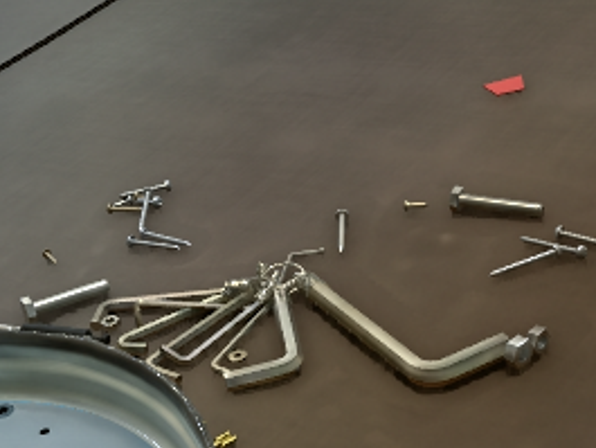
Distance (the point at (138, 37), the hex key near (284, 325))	48.2 centimeters
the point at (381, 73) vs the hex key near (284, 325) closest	the hex key near (284, 325)
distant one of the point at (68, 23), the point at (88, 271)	the point at (68, 23)
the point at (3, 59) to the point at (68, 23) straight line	7.5 centimeters
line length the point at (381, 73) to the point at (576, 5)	15.3 centimeters
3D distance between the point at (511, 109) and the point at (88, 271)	28.5 centimeters
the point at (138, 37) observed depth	101.2 centimeters
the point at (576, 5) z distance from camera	90.4 centimeters
